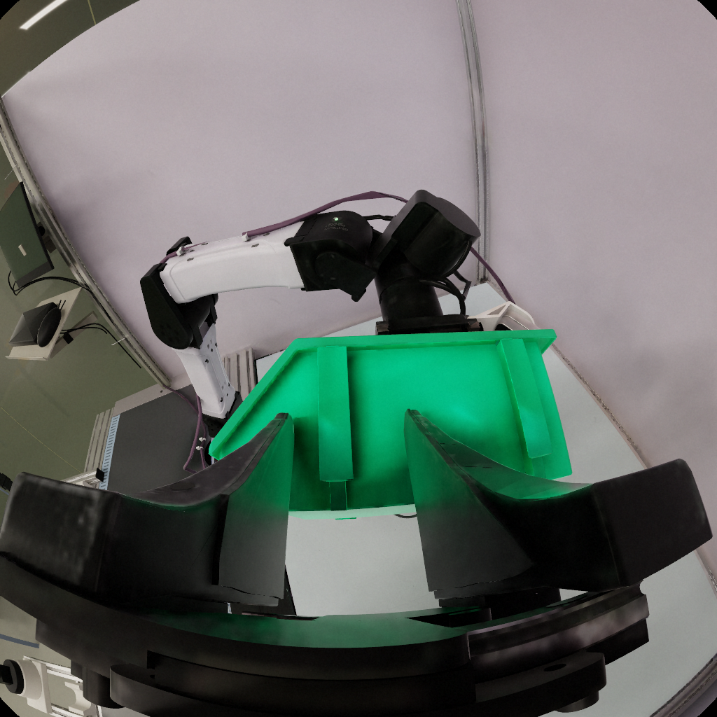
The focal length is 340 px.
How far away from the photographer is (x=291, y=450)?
5.40 inches

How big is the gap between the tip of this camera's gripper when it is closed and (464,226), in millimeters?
214

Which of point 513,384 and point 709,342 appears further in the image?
point 709,342

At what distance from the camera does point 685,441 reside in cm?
38.8

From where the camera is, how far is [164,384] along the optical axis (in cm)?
90.8

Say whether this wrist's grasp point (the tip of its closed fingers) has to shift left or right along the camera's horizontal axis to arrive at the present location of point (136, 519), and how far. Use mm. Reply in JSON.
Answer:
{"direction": "left", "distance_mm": 24}

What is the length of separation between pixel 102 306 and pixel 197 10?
28.14 inches

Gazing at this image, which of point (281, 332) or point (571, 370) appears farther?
point (281, 332)

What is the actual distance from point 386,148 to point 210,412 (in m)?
0.68

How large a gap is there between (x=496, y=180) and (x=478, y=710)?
3.017ft

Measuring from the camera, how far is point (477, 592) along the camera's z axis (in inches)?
2.53

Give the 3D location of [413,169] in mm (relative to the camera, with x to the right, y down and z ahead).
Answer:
(133, -456, 728)

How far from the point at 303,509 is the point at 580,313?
0.72 m

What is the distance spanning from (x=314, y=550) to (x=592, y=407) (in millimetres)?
625

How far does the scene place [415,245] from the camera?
291 millimetres

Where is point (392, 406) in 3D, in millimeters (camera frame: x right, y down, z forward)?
(16, 22, 155)

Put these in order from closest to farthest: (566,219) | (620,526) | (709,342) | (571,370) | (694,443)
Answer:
(620,526), (709,342), (694,443), (566,219), (571,370)

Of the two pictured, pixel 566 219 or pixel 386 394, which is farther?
pixel 566 219

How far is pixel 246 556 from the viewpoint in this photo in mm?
69

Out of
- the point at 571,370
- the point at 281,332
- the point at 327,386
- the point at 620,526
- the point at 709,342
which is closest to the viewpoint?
the point at 620,526

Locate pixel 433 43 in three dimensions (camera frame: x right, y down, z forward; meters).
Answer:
(0.167, -0.701, 0.512)

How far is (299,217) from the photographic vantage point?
327 millimetres

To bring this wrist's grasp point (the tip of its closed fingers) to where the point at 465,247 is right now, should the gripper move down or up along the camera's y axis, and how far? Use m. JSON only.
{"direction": "up", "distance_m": 0.118}

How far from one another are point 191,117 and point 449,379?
2.384 ft

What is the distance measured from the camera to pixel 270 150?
617mm

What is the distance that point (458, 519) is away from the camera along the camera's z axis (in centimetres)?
7.5

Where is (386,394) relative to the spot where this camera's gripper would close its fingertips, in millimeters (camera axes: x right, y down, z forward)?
(16, -2, 20)
